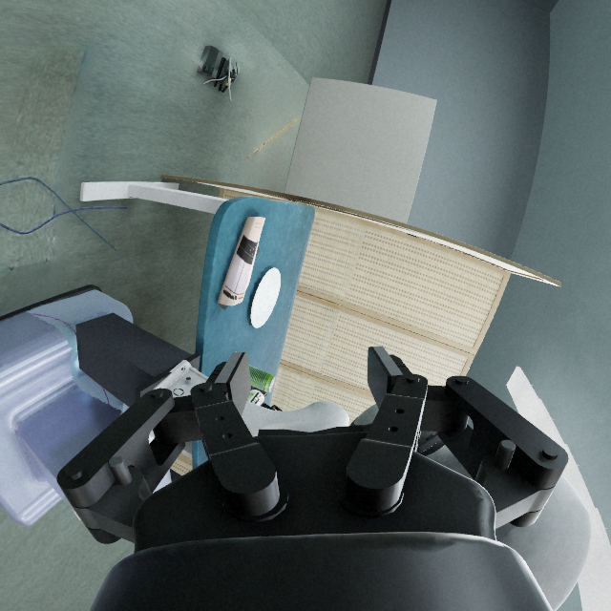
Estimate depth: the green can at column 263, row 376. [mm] 863 mm.
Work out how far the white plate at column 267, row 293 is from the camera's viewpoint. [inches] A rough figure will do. 40 in.
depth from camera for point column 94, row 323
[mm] 681 mm.
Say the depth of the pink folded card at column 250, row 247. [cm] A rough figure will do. 69 cm.
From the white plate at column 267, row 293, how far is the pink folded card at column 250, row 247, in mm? 338 mm.
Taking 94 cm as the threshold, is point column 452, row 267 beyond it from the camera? Yes.
